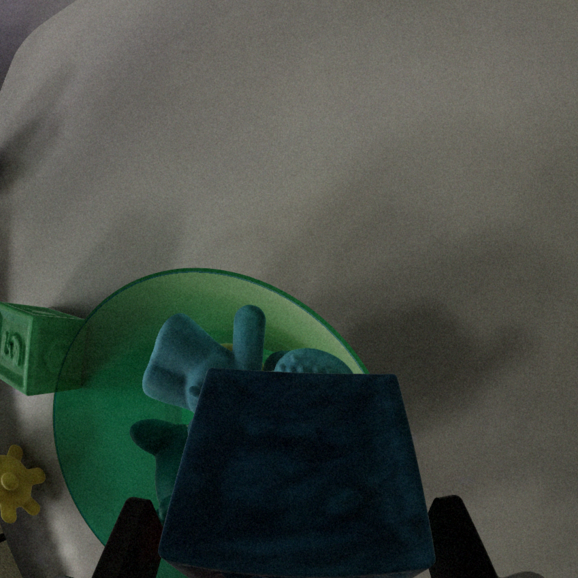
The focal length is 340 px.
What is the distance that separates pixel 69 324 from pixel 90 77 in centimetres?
26.0

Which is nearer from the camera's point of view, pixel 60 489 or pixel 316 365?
pixel 316 365

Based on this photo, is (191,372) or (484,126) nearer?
(191,372)

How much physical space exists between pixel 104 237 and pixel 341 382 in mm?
220

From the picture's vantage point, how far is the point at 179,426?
16.5cm

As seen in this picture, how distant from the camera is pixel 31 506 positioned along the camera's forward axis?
199 mm

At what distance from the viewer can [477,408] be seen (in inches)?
6.70

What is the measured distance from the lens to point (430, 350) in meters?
0.180

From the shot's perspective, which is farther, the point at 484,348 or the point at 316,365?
the point at 484,348

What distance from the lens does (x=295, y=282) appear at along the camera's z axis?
200mm

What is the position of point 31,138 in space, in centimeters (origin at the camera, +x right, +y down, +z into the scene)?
(-28.3, -16.5, 27.6)

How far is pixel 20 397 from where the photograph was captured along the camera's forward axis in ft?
0.770

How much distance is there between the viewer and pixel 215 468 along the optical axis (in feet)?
0.220

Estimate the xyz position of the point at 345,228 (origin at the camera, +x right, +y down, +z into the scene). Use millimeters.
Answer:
(33, -36, 199)

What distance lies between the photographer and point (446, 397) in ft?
0.574

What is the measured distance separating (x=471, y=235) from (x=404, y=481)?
0.540 feet

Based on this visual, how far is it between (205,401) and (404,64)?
25.4 cm
